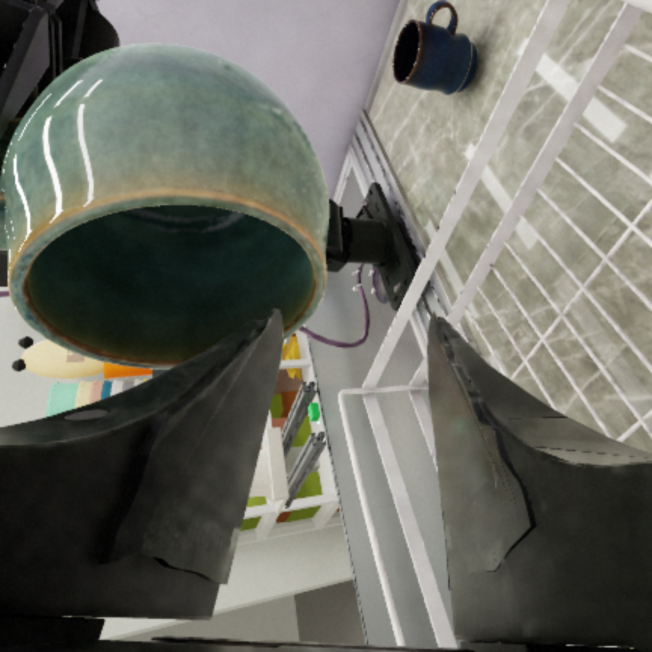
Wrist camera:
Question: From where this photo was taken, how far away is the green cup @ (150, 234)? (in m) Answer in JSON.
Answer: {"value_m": 0.210}

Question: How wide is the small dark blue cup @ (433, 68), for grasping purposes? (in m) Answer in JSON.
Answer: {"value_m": 0.090}

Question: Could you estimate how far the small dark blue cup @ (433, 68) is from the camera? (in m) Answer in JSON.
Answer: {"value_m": 0.473}

